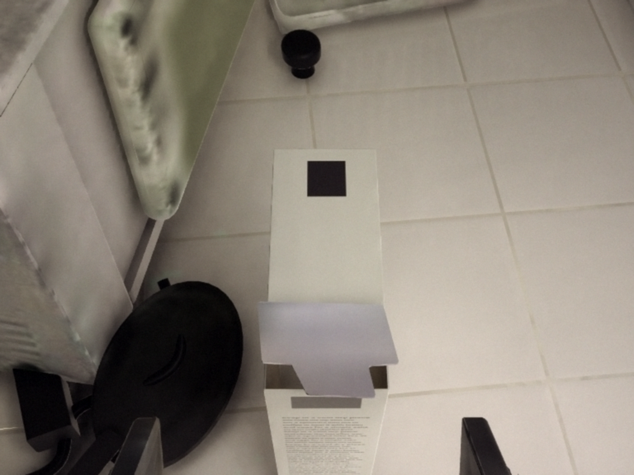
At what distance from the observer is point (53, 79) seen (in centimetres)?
29.2

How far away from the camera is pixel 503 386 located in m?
0.398

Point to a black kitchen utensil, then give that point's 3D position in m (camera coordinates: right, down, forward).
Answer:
(122, 401), at (-0.100, 0.084, 0.379)

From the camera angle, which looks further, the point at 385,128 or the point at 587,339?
the point at 385,128

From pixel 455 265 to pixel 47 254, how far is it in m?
0.238

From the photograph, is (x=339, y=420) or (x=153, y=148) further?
(x=153, y=148)

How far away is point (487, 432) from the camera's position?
184mm

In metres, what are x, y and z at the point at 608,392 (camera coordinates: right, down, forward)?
(0.157, 0.083, 0.395)

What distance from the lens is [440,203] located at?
464mm

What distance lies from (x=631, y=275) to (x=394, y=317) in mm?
145

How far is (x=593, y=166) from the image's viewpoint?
1.576ft

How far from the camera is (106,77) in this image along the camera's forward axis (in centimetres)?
32.0

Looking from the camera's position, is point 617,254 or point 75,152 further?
point 617,254

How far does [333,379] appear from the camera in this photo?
205 mm

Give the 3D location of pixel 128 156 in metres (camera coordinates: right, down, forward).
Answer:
(-0.093, -0.040, 0.363)

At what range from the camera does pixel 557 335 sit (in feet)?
1.359

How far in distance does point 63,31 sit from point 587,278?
31.5 centimetres

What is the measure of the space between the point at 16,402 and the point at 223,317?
0.120 meters
